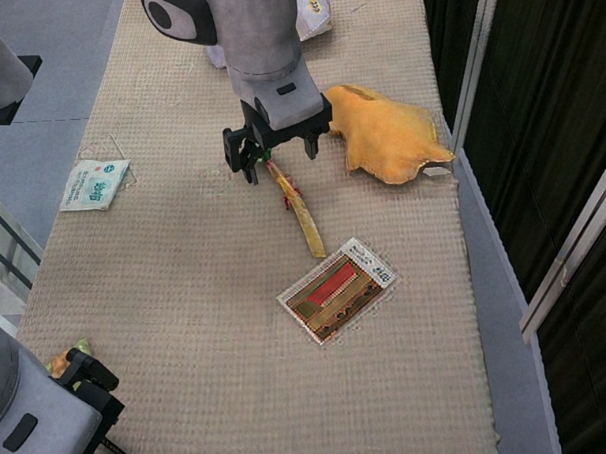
how far away is the card near (343, 292) from the camera in this shot

Approx. 72.6 centimetres

what is distance between the surface at (43, 345) and the long thin toy near (294, 199)

Approx. 38.9 centimetres

Need depth of the surface at (43, 345) from the camera.

Approx. 72.1 centimetres

Is it the long thin toy near (294, 199) or the surface at (27, 211) that's closer to the camera?

The long thin toy near (294, 199)

From where this photo was taken, how far away is the yellow plush toy near (369, 125)?

Approx. 81.1 centimetres

Tell me how far into the scene the surface at (124, 243) sits, measured from the camera.

Approx. 80.3 centimetres

Does the surface at (346, 174) fall at a range of less than 120 centimetres from the camera?

Yes

how far the card near (343, 292) from the yellow plush toy near (369, 125)

Approx. 25.3 centimetres

